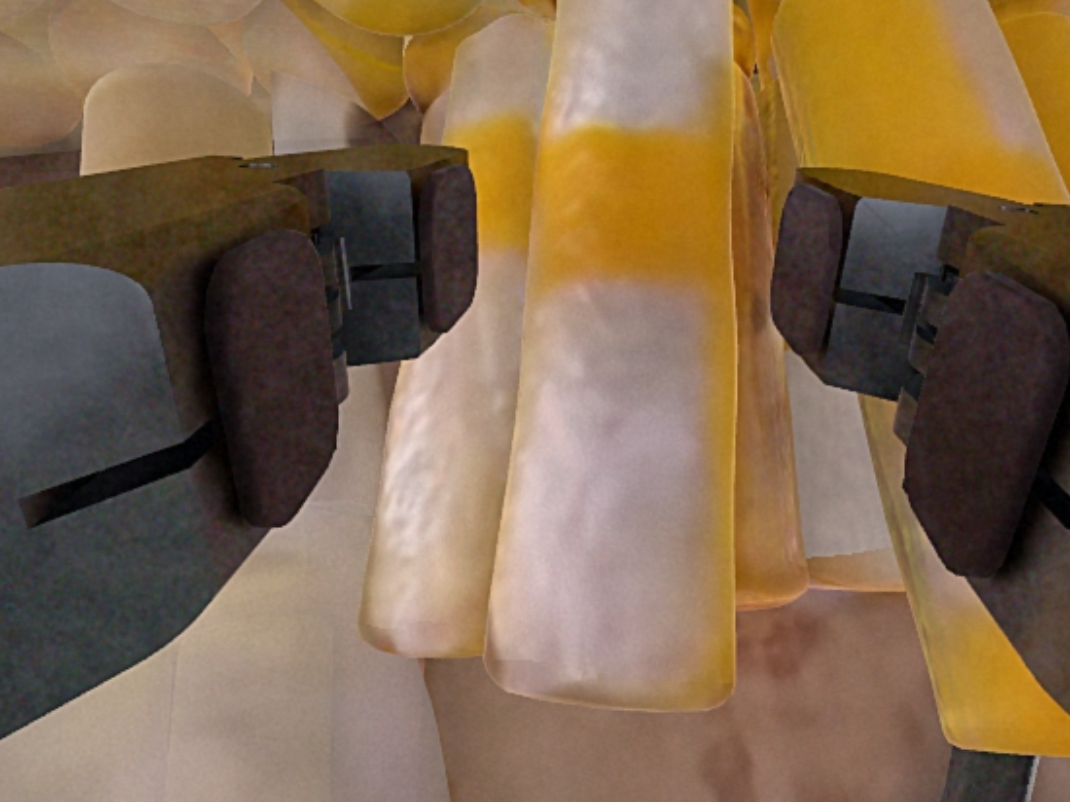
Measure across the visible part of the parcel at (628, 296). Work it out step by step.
Physical size ≈ 5.7 cm
Endpoints: (525, 296), (735, 298)
Size in the image = √((735 - 525)² + (298 - 296)²) = 210 px
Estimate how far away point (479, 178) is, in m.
0.239
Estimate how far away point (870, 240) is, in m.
0.107
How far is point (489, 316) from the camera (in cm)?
21.5
